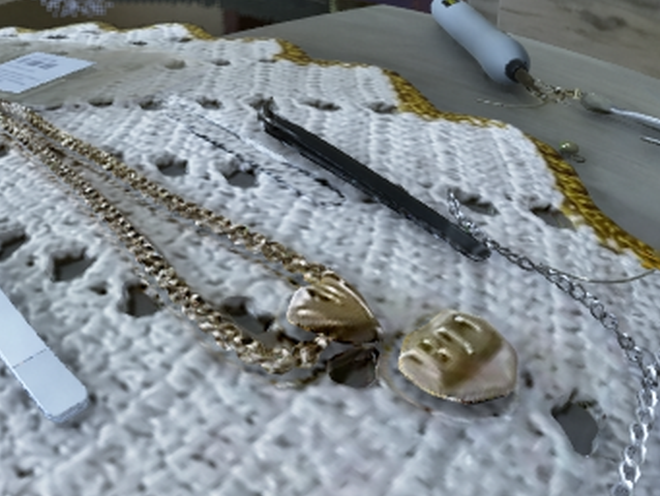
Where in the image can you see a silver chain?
(659,374)

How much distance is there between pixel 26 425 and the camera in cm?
10.9

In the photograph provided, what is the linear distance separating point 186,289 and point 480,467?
80 millimetres

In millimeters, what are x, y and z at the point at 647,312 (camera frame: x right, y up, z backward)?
(89, -17, -150)

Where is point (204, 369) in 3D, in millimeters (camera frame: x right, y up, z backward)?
(-27, -27, -127)

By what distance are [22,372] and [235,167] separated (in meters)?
0.12

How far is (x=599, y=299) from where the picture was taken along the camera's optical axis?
0.15m

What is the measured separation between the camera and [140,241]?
0.16 metres

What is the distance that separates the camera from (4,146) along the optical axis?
0.23 m

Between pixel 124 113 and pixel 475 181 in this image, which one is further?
pixel 124 113

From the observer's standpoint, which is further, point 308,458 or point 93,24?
point 93,24

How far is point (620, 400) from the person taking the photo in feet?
0.40

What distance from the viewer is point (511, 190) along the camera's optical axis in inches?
8.04

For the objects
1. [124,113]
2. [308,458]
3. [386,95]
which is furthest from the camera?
[386,95]

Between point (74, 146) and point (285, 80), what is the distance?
121mm

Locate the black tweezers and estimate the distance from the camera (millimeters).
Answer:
[463,241], 168 millimeters

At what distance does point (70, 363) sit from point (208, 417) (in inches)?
1.45

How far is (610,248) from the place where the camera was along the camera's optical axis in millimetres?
176

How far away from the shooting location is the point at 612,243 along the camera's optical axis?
0.18m
